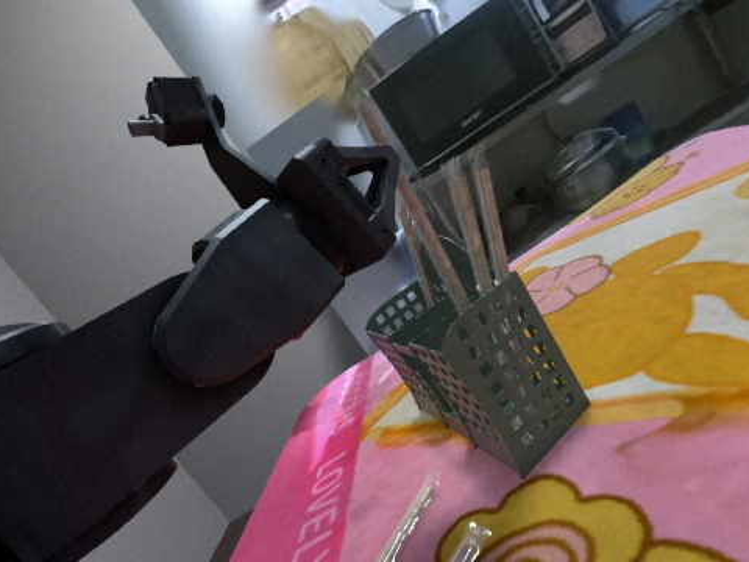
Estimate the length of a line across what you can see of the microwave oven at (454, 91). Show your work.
Actual span ≈ 50.0 cm
Endpoints: (393, 135), (545, 27)
Span in pixels = √((545 - 393)² + (135 - 27)²) = 186 px
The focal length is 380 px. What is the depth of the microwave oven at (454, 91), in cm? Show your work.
Depth = focal length · actual span / span in pixels = 380 · 50.0 / 186 = 102.2 cm
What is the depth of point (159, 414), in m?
0.143
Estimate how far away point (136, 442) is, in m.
0.137
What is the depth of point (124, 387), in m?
0.139
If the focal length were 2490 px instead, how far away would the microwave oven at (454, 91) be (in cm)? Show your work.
Depth = focal length · actual span / span in pixels = 2490 · 50.0 / 186 = 669.4 cm
